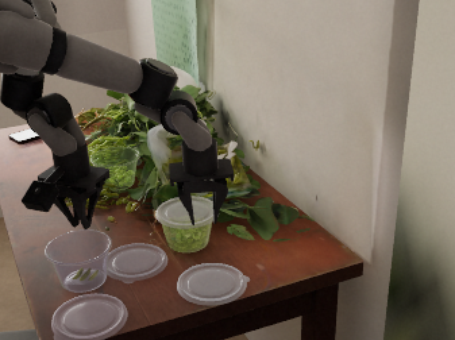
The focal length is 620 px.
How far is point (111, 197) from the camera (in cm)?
140.1
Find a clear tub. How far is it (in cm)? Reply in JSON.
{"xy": [88, 257], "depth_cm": 115.1}
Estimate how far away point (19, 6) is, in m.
0.814
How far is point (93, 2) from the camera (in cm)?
241.9
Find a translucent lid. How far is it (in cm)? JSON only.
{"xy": [192, 282], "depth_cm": 108.8}
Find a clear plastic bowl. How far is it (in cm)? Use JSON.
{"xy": [116, 161], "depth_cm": 149.9}
